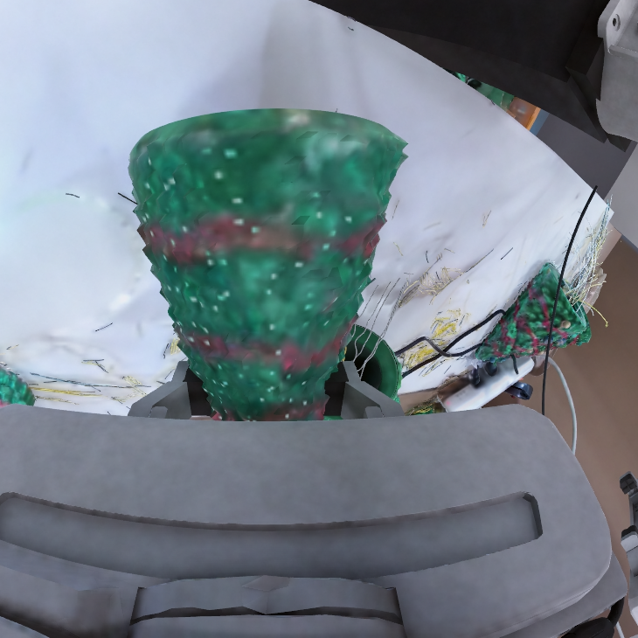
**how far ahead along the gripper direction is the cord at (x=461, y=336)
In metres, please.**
About 0.25 m along the axis.

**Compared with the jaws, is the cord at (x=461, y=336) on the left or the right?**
My answer: right.

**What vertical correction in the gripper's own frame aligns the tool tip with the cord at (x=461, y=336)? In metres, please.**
Move the gripper 0.13 m down.

